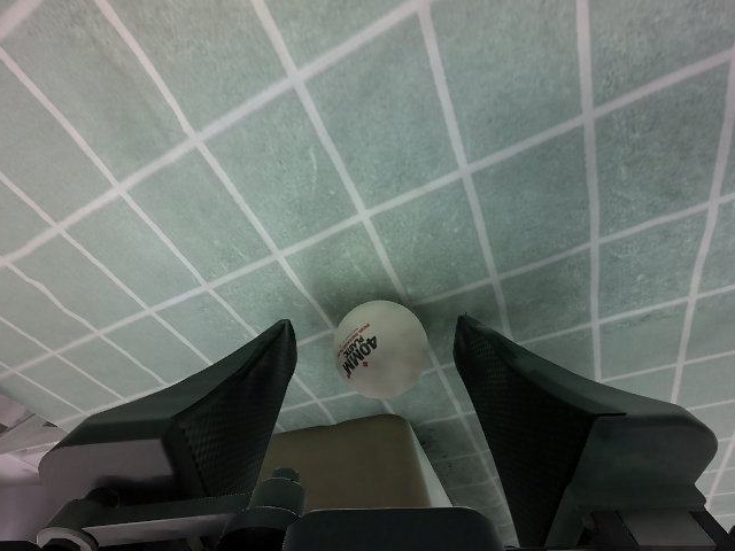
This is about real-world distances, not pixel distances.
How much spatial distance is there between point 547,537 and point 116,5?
6.81 inches

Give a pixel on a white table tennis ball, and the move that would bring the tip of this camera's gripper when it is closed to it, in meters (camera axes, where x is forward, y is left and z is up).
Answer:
(374, 356), offset (-0.021, 0.002, -0.004)

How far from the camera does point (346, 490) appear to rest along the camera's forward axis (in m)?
0.137

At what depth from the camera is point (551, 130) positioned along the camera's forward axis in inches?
3.44

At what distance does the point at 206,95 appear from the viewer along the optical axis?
0.284 feet

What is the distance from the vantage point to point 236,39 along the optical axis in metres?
0.079

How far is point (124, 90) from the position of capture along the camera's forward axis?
0.293ft

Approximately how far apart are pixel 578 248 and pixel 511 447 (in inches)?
3.18

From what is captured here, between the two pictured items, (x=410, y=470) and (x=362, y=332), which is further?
(x=410, y=470)

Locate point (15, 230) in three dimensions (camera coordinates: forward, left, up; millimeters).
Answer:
(120, 148, 19)

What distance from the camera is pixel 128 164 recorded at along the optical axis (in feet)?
0.327

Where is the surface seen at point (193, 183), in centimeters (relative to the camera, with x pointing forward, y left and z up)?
(10.1, 6.2, 3.4)

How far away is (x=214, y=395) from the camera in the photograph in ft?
0.212

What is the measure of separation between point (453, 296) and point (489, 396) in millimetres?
46

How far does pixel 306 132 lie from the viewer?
0.090 metres

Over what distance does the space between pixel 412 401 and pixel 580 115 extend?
6.17 inches

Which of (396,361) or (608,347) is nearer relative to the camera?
(396,361)

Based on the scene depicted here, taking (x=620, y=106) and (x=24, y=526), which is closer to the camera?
(x=620, y=106)
